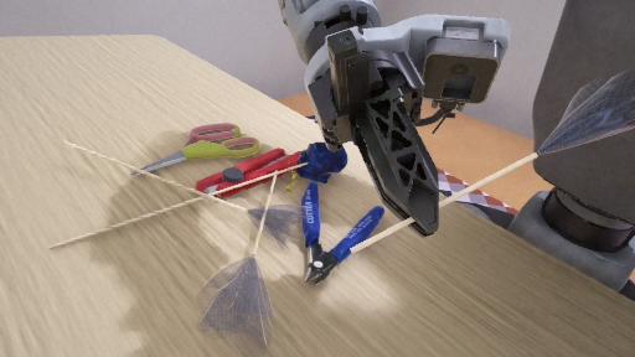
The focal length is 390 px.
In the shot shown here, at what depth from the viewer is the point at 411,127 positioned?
21.6 centimetres

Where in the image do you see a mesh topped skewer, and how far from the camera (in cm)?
(602, 97), 20.7 cm

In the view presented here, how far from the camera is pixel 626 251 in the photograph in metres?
0.449

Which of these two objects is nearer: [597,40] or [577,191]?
[597,40]

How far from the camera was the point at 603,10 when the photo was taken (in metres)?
0.316

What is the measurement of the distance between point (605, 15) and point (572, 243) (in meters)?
0.254

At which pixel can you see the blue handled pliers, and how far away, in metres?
[324, 268], 0.316 metres

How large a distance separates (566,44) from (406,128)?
253 mm

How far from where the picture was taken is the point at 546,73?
0.391 meters

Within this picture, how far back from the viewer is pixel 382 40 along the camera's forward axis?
0.223m

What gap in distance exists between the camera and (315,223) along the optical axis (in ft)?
1.176

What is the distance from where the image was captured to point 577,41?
13.59 inches

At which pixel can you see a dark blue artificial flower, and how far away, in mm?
[308,164], 436 mm

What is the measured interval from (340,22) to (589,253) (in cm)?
39.8

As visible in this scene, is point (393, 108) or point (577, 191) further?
point (577, 191)

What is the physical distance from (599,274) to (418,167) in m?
0.366

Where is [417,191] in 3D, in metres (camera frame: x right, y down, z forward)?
(0.051, 0.007, 0.202)

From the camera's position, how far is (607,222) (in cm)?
42.7

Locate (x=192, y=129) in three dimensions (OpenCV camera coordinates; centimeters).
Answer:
(-15.5, -6.1, 49.0)

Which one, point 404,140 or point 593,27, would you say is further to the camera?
point 593,27
